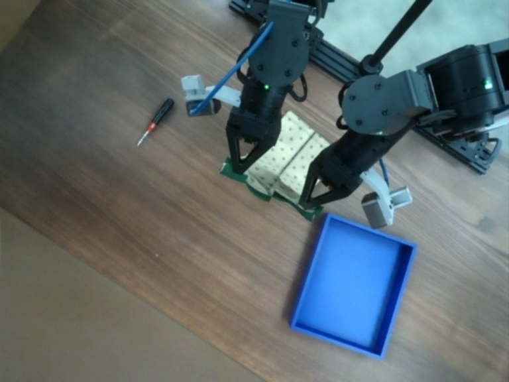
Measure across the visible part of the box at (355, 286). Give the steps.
Real span: about 23.8 cm
Edges: (304, 269), (400, 301)
Span in pixels = sqrt((400 - 304)^2 + (301 - 269)^2) = 101 px
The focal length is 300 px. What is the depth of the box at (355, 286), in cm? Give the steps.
Distance = focal length * real span / span in pixels = 300 * 23.8 / 101 = 70.7 cm
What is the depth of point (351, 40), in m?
1.580
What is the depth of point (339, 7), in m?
1.591
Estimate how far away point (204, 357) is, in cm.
64.1
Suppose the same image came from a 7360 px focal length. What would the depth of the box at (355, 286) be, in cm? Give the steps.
Distance = focal length * real span / span in pixels = 7360 * 23.8 / 101 = 1734.3 cm
